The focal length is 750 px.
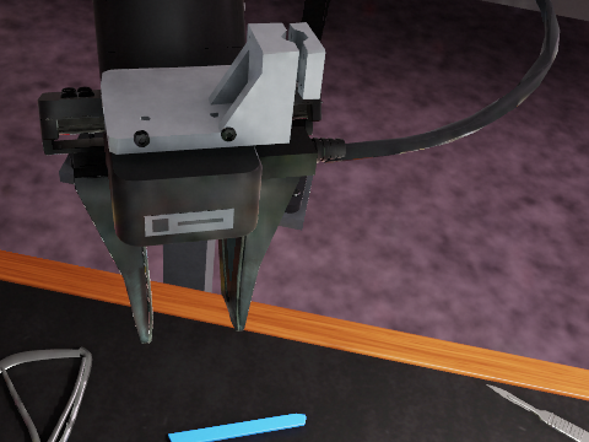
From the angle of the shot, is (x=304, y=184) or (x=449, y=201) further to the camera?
(x=449, y=201)

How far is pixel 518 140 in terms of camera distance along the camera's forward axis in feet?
6.71

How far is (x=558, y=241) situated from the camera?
70.69 inches

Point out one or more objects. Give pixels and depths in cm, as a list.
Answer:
- light blue stick [179, 440]: 49.4 cm

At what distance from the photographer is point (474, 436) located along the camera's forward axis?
1.729 ft

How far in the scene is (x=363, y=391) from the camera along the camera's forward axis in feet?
1.78

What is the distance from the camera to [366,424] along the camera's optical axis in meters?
0.52

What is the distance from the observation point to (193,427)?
19.89 inches

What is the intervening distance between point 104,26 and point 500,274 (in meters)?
1.53

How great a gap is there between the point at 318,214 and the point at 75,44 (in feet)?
2.91

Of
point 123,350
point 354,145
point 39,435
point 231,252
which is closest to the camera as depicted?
point 354,145

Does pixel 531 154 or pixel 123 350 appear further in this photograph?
pixel 531 154

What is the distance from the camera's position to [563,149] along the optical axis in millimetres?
2044

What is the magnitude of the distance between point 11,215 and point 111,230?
147.4cm

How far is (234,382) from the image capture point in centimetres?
53.3

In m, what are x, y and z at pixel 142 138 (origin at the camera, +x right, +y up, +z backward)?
(-0.041, 0.022, -0.203)

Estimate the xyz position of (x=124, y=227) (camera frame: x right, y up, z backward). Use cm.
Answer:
(-4.8, -0.2, -21.0)

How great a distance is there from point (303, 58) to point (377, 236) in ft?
5.05
